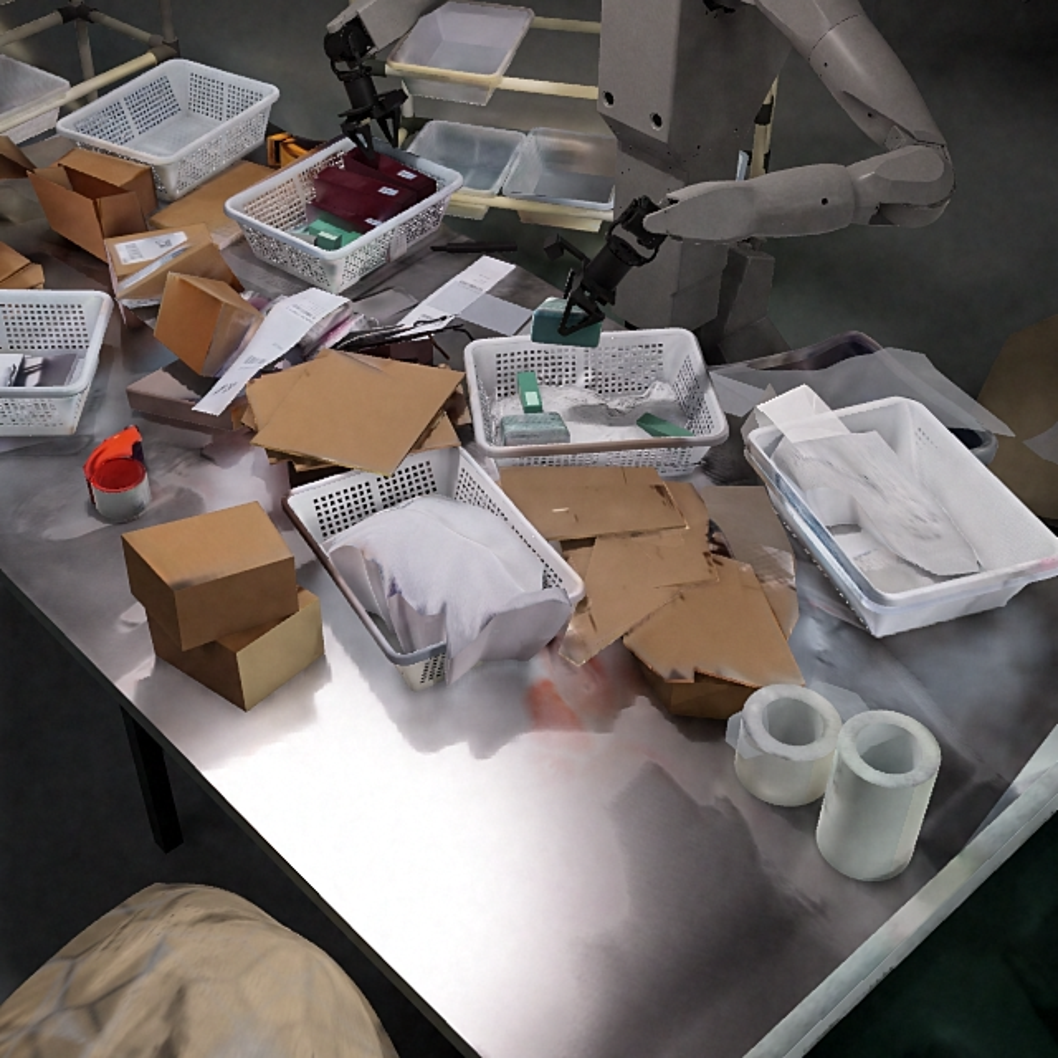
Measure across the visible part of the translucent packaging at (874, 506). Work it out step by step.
Real size ≈ 36.9 cm
Edge pixels: (778, 396), (932, 573)
Size in the image = √((932 − 778)² + (573 − 396)²) = 235 px
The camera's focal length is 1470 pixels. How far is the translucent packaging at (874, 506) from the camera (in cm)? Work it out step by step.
Depth = focal length × real size ÷ size in the image = 1470 × 36.9 ÷ 235 = 230.8 cm
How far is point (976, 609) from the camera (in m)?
2.19
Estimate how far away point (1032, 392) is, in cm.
351.6
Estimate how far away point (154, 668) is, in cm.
209.1
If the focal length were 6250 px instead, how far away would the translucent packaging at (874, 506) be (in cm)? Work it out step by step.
Depth = focal length × real size ÷ size in the image = 6250 × 36.9 ÷ 235 = 981.4 cm
